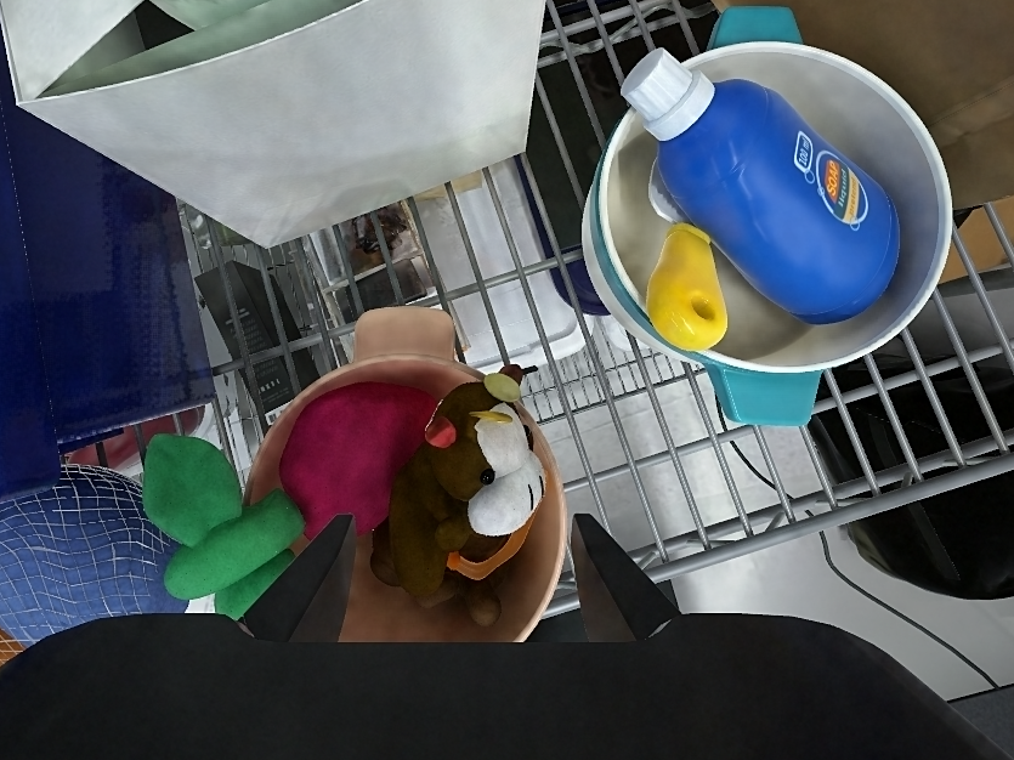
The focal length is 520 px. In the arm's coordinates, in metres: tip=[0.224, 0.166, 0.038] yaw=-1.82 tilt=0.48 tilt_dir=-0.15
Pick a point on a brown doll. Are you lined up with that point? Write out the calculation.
Brown doll: at (476, 465)
Where the gripper would land: (469, 493)
Error right in the picture: about 0.002 m
Error up in the picture: about 0.009 m
Picture right, in the arm's axes = (cos(yaw), sin(yaw)) = (cos(-1.82), sin(-1.82)) = (-0.247, -0.969)
Picture up, in the arm's axes = (-sin(yaw), cos(yaw)) = (0.969, -0.247)
Move = error right * picture right + error up * picture up = 0.002 * (-0.247, -0.969) + 0.009 * (0.969, -0.247) = (0.008, -0.004) m
Target = tip + move = (0.224, 0.166) + (0.008, -0.004) = (0.232, 0.162) m
Length of the move = sqrt(0.008^2 + (-0.004)^2) = 0.009 m
Lined up (within 0.02 m)? 0.009 < 0.02, so yes
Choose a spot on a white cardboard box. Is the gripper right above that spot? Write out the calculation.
White cardboard box: at (157, 90)
Where the gripper would land: (469, 493)
Error right in the picture: about -0.073 m
Error up in the picture: about 0.106 m
Picture right, in the arm's axes = (cos(yaw), sin(yaw)) = (cos(-1.82), sin(-1.82)) = (-0.247, -0.969)
Picture up, in the arm's axes = (-sin(yaw), cos(yaw)) = (0.969, -0.247)
Move = error right * picture right + error up * picture up = -0.073 * (-0.247, -0.969) + 0.106 * (0.969, -0.247) = (0.121, 0.045) m
Target = tip + move = (0.224, 0.166) + (0.121, 0.045) = (0.345, 0.211) m
Length of the move = sqrt(0.121^2 + 0.045^2) = 0.129 m
Lined up (within 0.02 m)? 0.129 >= 0.02, so no
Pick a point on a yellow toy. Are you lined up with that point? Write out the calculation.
Yellow toy: at (678, 306)
Where the gripper would land: (469, 493)
Error right in the picture: about 0.067 m
Error up in the picture: about 0.059 m
Picture right, in the arm's axes = (cos(yaw), sin(yaw)) = (cos(-1.82), sin(-1.82)) = (-0.247, -0.969)
Picture up, in the arm's axes = (-sin(yaw), cos(yaw)) = (0.969, -0.247)
Move = error right * picture right + error up * picture up = 0.067 * (-0.247, -0.969) + 0.059 * (0.969, -0.247) = (0.041, -0.079) m
Target = tip + move = (0.224, 0.166) + (0.041, -0.079) = (0.265, 0.087) m
Length of the move = sqrt(0.041^2 + (-0.079)^2) = 0.089 m
Lined up (within 0.02 m)? 0.089 >= 0.02, so no
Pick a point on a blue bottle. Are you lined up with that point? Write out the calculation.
Blue bottle: at (745, 156)
Where the gripper would land: (469, 493)
Error right in the picture: about 0.092 m
Error up in the picture: about 0.110 m
Picture right, in the arm's axes = (cos(yaw), sin(yaw)) = (cos(-1.82), sin(-1.82)) = (-0.247, -0.969)
Picture up, in the arm's axes = (-sin(yaw), cos(yaw)) = (0.969, -0.247)
Move = error right * picture right + error up * picture up = 0.092 * (-0.247, -0.969) + 0.110 * (0.969, -0.247) = (0.084, -0.116) m
Target = tip + move = (0.224, 0.166) + (0.084, -0.116) = (0.308, 0.050) m
Length of the move = sqrt(0.084^2 + (-0.116)^2) = 0.143 m
Lined up (within 0.02 m)? 0.143 >= 0.02, so no
